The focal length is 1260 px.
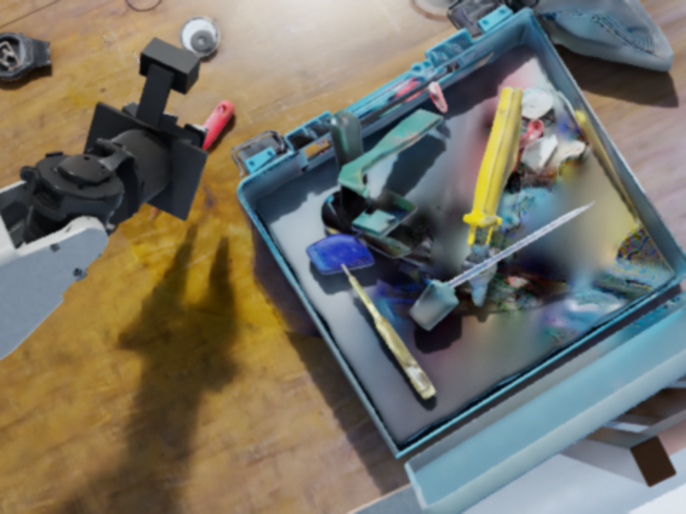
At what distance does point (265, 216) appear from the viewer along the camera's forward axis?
118.9 cm

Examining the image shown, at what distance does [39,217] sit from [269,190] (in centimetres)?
32.4

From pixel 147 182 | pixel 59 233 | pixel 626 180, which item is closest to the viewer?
pixel 59 233

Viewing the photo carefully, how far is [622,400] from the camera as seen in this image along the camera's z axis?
0.815 m

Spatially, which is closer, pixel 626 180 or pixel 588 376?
pixel 588 376

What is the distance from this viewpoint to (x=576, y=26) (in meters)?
1.179

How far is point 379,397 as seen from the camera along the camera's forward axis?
1.156m

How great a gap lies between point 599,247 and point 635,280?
0.045 m

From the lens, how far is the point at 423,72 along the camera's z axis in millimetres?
1152

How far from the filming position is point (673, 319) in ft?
3.503

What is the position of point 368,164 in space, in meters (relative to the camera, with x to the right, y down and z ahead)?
(0.022, -0.083, 1.128)

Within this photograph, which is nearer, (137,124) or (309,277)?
(137,124)

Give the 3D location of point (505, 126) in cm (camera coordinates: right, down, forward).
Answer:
(14.6, -11.8, 112.9)

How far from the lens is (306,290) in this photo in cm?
117.5

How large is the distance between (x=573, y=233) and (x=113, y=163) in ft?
1.477

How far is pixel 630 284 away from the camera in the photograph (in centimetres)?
115.9

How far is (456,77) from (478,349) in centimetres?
25.4
